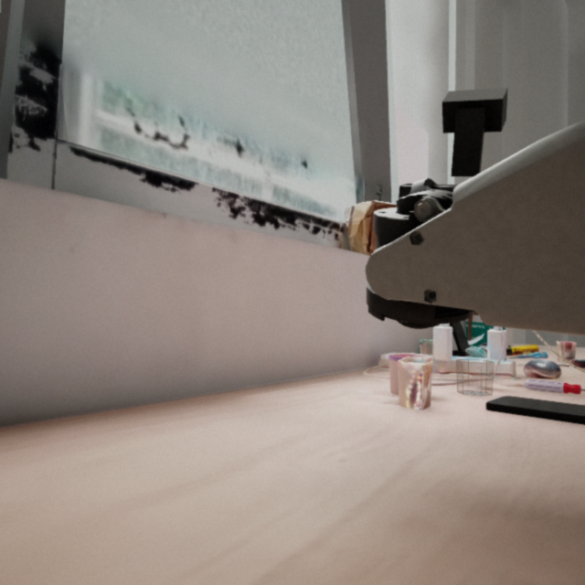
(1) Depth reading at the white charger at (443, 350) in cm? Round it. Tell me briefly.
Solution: The camera is 85 centimeters from the white charger at (443, 350).
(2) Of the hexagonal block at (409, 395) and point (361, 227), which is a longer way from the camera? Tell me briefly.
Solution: Farther: point (361, 227)
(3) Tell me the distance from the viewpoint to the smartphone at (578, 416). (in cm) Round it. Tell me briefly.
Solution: Somewhere near 48 centimeters.
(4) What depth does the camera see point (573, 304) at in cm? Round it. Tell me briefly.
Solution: 21 centimeters, roughly.
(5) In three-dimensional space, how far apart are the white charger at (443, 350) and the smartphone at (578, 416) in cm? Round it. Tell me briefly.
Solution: 37 centimeters or so.
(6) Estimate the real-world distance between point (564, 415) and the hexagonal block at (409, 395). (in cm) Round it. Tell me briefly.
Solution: Approximately 15 centimeters.
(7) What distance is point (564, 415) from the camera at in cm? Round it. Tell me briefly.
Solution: Maybe 49 centimeters.
